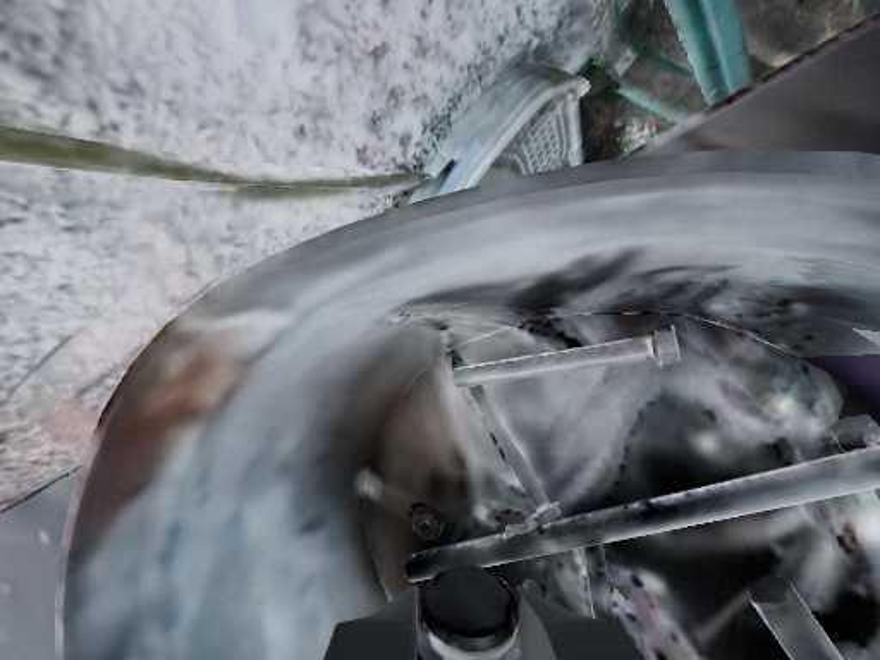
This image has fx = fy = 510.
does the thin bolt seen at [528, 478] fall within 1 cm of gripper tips No.
